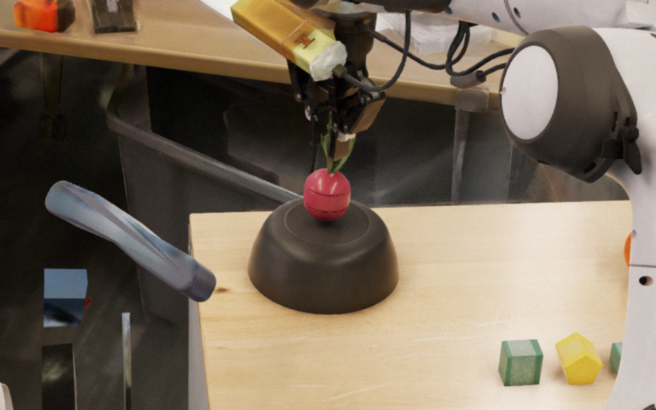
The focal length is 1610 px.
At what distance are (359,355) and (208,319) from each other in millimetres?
169

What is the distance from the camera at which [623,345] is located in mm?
1140

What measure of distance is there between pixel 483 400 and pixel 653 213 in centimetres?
55.3

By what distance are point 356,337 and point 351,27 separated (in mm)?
331

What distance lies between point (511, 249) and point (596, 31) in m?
0.716

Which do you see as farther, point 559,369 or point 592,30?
point 559,369

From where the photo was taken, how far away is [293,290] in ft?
5.693

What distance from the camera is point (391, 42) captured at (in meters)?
1.593

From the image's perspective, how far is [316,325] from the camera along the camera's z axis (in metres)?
1.723

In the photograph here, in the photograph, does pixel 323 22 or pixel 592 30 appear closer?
pixel 592 30

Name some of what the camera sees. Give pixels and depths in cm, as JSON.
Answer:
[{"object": "green cube", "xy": [522, 368], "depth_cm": 163.8}, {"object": "red toy radish", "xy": [335, 186], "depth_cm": 173.5}, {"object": "black bowl", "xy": [350, 270], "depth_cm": 173.0}, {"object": "yellow pentagonal block", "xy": [579, 359], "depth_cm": 163.8}]

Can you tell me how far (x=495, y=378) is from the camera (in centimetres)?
165.9

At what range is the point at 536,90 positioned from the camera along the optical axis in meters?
1.145

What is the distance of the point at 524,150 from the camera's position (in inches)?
46.24

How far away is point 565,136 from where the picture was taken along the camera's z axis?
113.8 centimetres

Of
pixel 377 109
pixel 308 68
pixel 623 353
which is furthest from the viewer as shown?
pixel 377 109

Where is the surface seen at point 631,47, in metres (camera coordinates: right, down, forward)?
(0.219, -0.114, 1.161)

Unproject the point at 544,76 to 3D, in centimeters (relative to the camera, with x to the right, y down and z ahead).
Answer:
(15.3, -9.1, 114.2)
